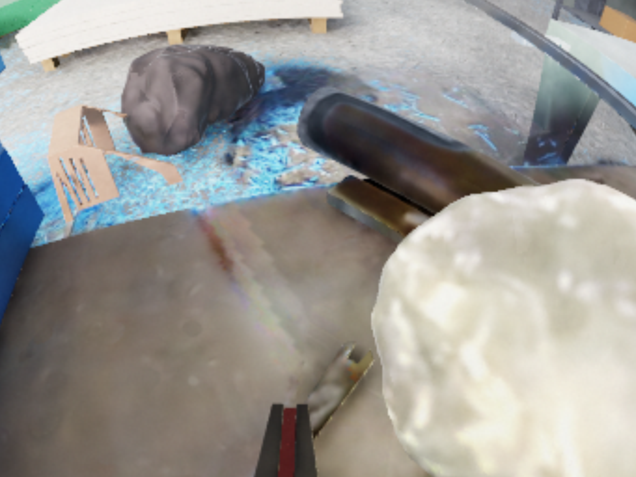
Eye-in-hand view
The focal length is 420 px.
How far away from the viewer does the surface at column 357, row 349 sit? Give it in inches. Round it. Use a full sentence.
From the viewpoint of this photo, the surface at column 357, row 349 is 8 inches away.
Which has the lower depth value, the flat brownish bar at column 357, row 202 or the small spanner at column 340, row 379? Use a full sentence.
Of the flat brownish bar at column 357, row 202 and the small spanner at column 340, row 379, the lower depth value goes to the small spanner.
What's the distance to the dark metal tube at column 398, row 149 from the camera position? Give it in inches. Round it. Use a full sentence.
The photo places the dark metal tube at column 398, row 149 at a depth of 9 inches.
